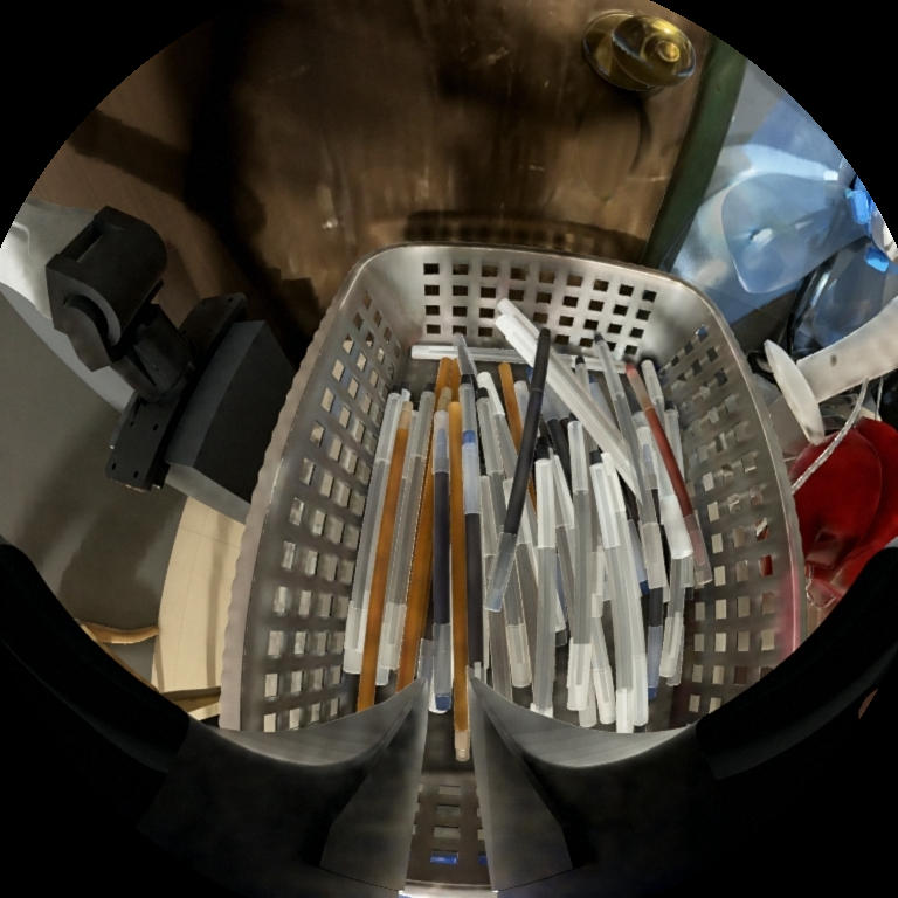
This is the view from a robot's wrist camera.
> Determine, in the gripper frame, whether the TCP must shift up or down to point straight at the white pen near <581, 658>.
down
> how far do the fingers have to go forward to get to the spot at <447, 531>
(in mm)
62 millimeters
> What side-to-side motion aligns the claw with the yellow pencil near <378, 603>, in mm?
left by 31 millimeters
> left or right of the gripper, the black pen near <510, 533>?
right
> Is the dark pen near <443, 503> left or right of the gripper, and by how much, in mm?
left by 2 millimeters
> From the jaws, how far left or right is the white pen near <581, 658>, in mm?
right by 56 millimeters
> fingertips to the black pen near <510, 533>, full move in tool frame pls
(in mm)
right by 26 millimeters; up by 31 millimeters; forward by 52 millimeters
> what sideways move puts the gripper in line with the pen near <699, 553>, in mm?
right by 113 millimeters
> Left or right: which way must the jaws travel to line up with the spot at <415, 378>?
left
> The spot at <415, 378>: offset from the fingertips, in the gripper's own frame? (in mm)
left by 21 millimeters; up by 91 millimeters; forward by 142 millimeters
